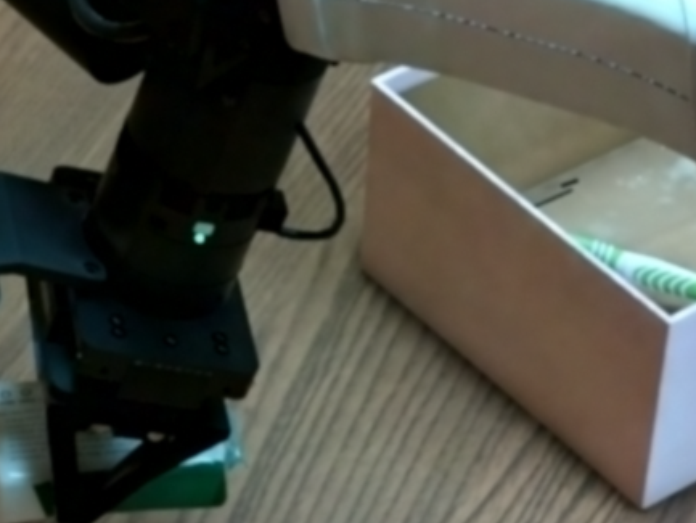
Judging from the image, how far is pixel (196, 259) from pixel (433, 506) (m)? -> 0.23
Please tell me the depth of pixel (513, 279) as seen from the camera. [m] -> 1.28
how far away is pixel (139, 192) from the camera in this shot
[m] -> 1.07
Pixel (695, 235) is how far from the camera (m)? -> 1.40
Next: depth of pixel (429, 84) minus depth of pixel (87, 356). [m] -> 0.26
Depth check: which is nearer the camera, pixel (196, 259) or pixel (433, 506)? -> pixel (196, 259)
Next, the distance between pixel (429, 84) and pixel (87, 356). [m] -> 0.31
Distance of pixel (695, 235) relative to pixel (139, 192) (m)? -> 0.40
